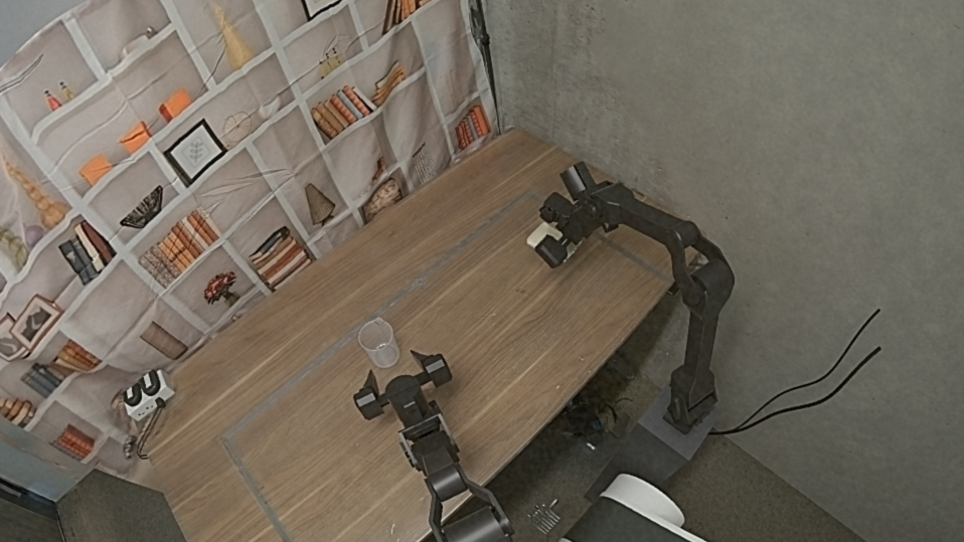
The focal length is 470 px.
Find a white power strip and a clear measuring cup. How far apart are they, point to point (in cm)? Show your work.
White power strip: pixel (155, 395), depth ≈ 94.9 cm
Clear measuring cup: pixel (380, 335), depth ≈ 103.7 cm
Offset across the image ≈ 60.7 cm
Depth offset = 103.7 - 94.9 = 8.8 cm
Distance = √(offset across the image² + depth offset²) = √(60.7² + 8.8²) = 61.3 cm
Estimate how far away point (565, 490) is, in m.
1.60
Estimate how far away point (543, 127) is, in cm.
146.6
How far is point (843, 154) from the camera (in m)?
0.78
